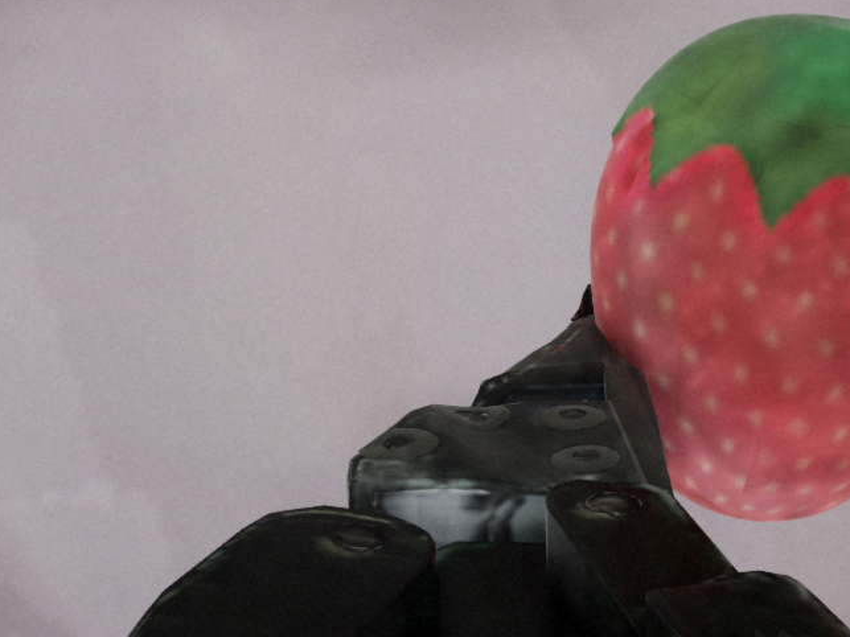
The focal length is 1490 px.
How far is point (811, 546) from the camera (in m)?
0.309
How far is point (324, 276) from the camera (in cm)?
30.7
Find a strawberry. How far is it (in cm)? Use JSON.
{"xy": [820, 286], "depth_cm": 15.7}
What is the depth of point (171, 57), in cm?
30.2
